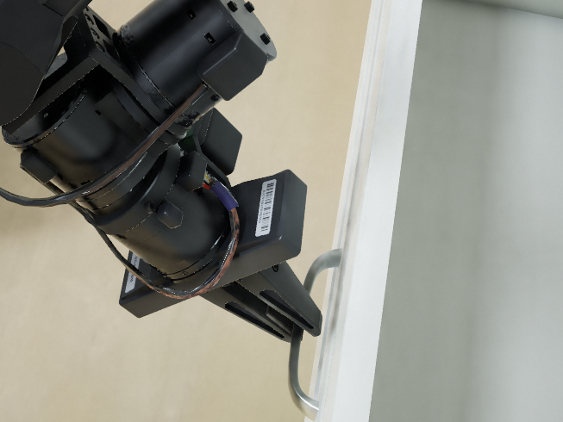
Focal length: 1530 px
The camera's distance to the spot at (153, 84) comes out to 70.0 cm.
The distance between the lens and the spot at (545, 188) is 100.7 cm.
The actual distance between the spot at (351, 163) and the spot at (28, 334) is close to 38.1 cm.
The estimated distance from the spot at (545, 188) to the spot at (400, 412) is 21.0 cm.
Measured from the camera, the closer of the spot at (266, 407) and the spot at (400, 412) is the spot at (400, 412).
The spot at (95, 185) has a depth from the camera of 70.9 cm.
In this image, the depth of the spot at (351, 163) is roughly 96.9 cm.
